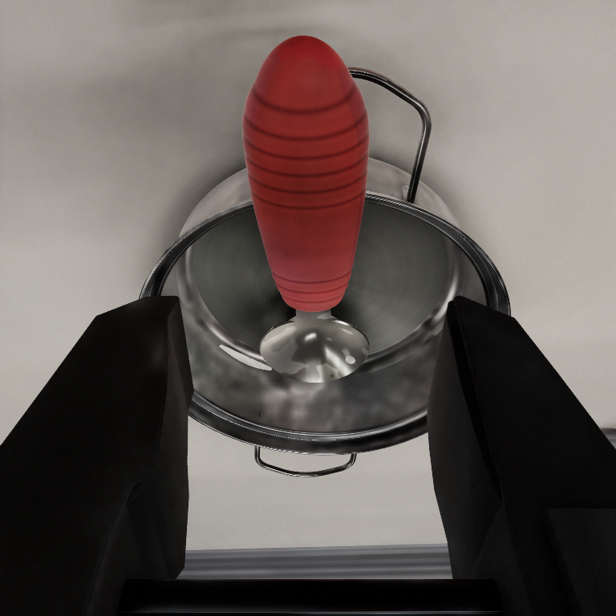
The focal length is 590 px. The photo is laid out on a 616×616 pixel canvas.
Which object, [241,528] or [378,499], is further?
[241,528]

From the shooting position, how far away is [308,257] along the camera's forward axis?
0.130 meters

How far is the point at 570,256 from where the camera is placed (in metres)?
0.177

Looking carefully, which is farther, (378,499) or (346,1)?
(378,499)

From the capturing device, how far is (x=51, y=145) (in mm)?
154

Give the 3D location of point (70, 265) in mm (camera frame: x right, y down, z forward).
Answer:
(-72, -13, 181)

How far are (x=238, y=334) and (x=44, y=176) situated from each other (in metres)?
0.076

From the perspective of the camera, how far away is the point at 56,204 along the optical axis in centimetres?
16.6

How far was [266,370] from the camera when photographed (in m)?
0.206

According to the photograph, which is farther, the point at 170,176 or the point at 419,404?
the point at 419,404

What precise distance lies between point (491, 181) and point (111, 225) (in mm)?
107

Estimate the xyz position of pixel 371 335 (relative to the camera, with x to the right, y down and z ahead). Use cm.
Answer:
(2.1, 0.9, 19.9)

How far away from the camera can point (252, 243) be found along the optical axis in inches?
6.79

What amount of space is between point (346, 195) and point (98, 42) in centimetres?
7.2

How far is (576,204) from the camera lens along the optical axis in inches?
6.48

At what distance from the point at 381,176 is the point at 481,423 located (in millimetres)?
90

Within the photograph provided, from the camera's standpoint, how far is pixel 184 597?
0.194 ft
